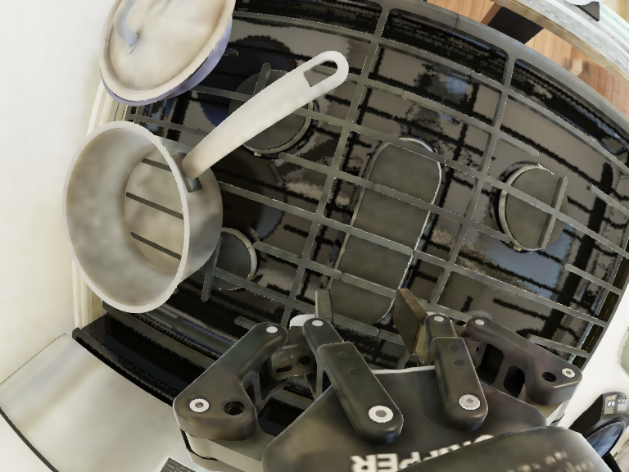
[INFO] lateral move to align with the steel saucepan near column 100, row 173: Left: 282 mm
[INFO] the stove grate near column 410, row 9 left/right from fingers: Right: 79 mm
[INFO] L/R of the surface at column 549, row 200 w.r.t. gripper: Right
